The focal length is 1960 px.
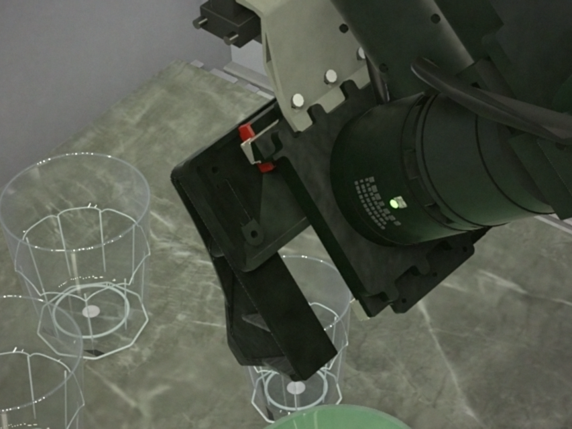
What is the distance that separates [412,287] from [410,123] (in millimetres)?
88

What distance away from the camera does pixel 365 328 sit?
110.0cm

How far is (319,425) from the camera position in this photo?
102.7cm

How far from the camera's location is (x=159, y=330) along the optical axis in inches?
43.57

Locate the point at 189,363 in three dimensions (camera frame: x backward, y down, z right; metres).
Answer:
(-1.085, 0.083, -0.053)

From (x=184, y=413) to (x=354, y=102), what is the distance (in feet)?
1.047

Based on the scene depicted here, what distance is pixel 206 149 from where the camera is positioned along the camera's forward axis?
0.767 meters

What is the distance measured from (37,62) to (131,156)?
8.6 centimetres

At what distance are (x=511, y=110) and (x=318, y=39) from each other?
140 millimetres

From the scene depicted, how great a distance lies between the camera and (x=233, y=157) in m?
0.776

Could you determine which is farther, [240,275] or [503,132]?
[240,275]

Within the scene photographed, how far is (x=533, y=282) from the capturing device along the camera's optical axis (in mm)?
1122

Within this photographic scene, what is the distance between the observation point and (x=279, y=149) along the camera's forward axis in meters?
0.767

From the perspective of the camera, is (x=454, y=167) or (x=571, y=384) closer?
(x=454, y=167)

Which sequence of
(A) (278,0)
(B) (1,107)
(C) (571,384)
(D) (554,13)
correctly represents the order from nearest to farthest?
(D) (554,13)
(A) (278,0)
(C) (571,384)
(B) (1,107)

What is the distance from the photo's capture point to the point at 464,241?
0.817 m

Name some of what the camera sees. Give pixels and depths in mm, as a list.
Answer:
- clear glass (76, 206): 1105 mm

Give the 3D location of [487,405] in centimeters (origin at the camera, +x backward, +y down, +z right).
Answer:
(-105.1, 10.2, 10.8)
